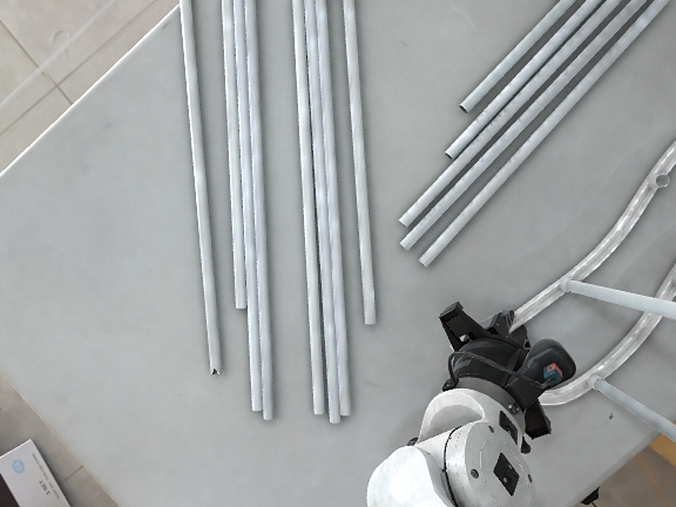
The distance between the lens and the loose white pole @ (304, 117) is 59 cm.
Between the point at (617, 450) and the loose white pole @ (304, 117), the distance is 51 cm.
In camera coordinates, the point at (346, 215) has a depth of 61 cm.
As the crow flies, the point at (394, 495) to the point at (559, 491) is 35 cm.
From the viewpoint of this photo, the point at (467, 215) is 59 cm away.
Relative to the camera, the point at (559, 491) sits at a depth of 60 cm.
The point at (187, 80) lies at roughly 60 cm from the camera.
